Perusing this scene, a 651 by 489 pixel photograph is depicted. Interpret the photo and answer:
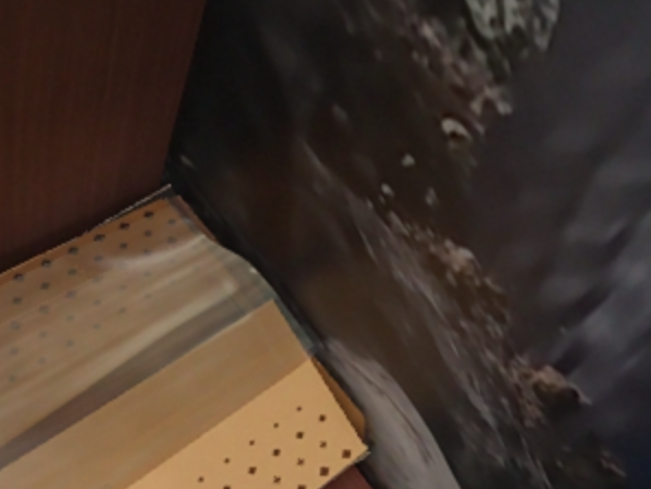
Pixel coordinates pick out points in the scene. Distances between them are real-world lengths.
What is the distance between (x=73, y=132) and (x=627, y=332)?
20.00 inches

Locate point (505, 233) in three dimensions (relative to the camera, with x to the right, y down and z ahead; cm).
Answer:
(12.2, -0.7, 61.8)

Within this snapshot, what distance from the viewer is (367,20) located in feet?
2.081

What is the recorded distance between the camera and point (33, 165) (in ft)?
2.716

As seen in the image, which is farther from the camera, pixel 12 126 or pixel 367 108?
pixel 12 126

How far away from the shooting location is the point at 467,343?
706mm

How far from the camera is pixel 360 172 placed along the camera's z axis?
0.720 metres

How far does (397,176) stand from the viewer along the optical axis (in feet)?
2.246

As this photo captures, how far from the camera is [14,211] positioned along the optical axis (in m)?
0.872

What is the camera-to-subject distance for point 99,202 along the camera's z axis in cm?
96.4

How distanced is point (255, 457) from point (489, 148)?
38.8 cm

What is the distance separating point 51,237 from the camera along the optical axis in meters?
0.958

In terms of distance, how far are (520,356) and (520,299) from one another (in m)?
0.051

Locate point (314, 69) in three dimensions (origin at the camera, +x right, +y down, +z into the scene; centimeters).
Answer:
(-0.8, -13.5, 70.8)

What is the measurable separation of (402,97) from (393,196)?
3.48 inches

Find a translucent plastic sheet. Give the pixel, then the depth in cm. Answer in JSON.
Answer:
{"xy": [88, 373], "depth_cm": 80.9}
